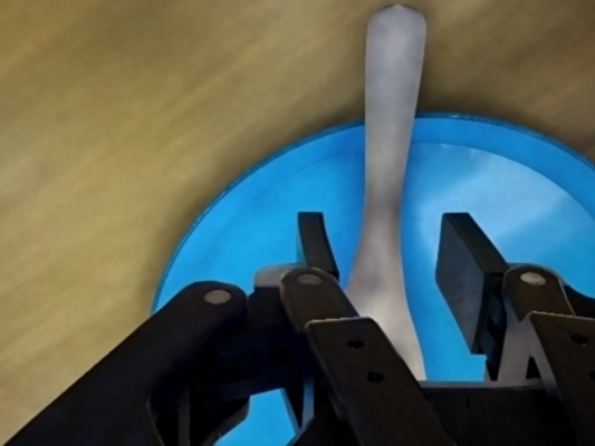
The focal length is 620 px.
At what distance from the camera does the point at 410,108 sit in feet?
0.569

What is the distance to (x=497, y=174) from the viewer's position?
19.6 centimetres

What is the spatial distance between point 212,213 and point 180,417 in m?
0.094

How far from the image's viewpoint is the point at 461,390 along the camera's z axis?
0.325 ft

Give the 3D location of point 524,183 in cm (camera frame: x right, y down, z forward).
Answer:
(7.1, -1.2, 19.7)

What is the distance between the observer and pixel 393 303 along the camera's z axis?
0.205 metres

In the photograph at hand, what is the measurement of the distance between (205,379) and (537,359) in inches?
2.38

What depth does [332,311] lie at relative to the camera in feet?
0.368

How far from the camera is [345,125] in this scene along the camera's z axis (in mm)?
180

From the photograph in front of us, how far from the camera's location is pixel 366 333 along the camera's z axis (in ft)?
0.326

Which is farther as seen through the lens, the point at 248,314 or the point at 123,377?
the point at 248,314

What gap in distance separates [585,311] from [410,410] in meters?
0.062

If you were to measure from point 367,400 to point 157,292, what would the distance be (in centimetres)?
12.6

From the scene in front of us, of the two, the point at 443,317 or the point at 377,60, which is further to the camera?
the point at 443,317

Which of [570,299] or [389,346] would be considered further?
[570,299]

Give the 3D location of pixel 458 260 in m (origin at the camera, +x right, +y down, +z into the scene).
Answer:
(0.041, 0.009, 0.158)

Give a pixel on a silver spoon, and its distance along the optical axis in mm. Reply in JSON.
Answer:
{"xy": [383, 123], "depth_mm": 176}

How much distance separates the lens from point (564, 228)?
203 millimetres
